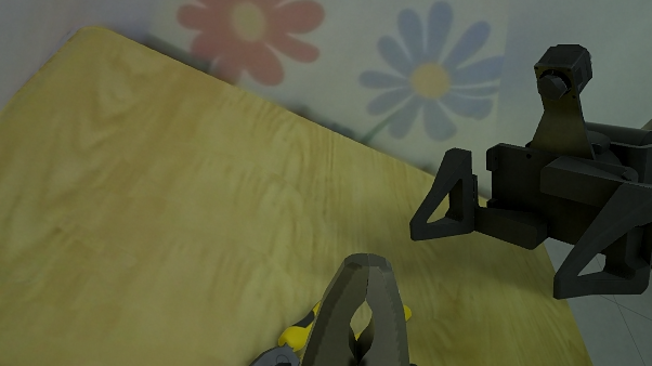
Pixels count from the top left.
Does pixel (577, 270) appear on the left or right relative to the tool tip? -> right
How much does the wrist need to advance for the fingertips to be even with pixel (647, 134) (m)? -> 0.278 m
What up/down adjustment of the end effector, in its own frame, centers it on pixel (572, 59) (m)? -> up 0.030 m
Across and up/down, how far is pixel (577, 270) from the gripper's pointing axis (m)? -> right 0.123 m, down 0.068 m
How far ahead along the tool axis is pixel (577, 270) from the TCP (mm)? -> 147 mm
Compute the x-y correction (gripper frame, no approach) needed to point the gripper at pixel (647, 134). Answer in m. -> right 0.224 m, down 0.034 m
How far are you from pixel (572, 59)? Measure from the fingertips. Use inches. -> 10.8 in
